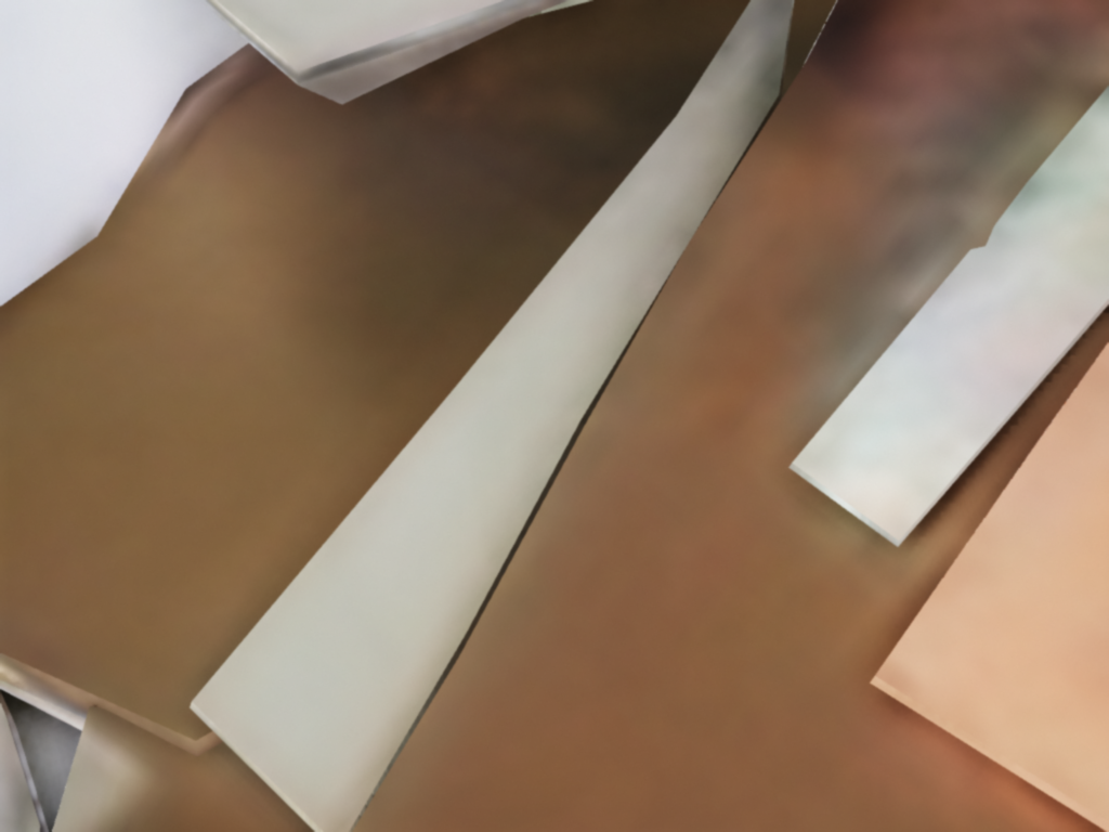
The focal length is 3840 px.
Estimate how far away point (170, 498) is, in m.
0.804
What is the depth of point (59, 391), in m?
0.819
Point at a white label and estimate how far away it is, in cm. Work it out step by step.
Pixel: (918, 441)
Endpoints: (948, 276), (1054, 366)
Apparent size = sqrt((1054 - 948)**2 + (366 - 276)**2) = 139 px
Real size ~ 2.8 cm
Distance from the camera = focal length * real size / apparent size = 3840 * 2.8 / 139 = 77.4 cm
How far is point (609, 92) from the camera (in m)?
0.863
